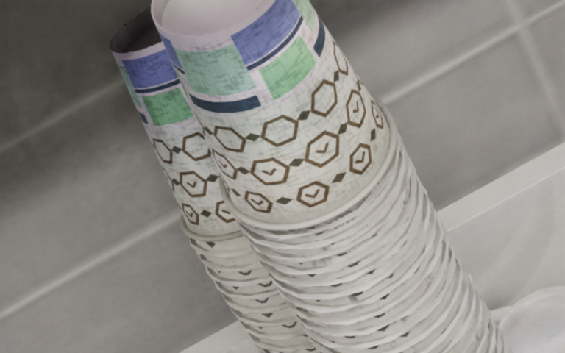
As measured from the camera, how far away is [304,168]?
0.67 m

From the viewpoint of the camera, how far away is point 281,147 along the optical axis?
0.66 metres

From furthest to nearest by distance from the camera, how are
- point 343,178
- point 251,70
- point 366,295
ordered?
1. point 366,295
2. point 343,178
3. point 251,70

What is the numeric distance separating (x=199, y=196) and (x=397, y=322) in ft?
0.42

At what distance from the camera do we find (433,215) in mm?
746

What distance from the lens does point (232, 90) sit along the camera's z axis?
0.64 metres

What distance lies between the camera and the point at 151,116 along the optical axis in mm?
781

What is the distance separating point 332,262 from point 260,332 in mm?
146

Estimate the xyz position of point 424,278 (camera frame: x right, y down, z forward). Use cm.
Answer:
(6.9, 5.0, 73.4)

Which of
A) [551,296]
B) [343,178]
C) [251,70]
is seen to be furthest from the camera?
[551,296]

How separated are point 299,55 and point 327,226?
8.9 cm

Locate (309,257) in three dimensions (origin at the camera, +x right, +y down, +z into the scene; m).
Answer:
(0.013, 0.038, 0.703)

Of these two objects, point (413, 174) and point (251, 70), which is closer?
point (251, 70)

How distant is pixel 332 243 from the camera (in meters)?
0.70

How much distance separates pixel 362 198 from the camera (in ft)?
2.24

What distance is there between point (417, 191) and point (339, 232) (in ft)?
0.19

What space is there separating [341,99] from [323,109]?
0.040ft

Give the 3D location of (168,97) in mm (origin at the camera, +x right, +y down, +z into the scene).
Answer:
(-58, -40, 768)

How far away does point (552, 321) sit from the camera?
0.92 meters

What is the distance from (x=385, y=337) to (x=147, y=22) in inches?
8.44

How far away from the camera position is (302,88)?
25.47 inches

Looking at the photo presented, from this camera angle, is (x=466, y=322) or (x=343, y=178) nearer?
(x=343, y=178)

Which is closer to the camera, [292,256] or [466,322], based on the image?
[292,256]
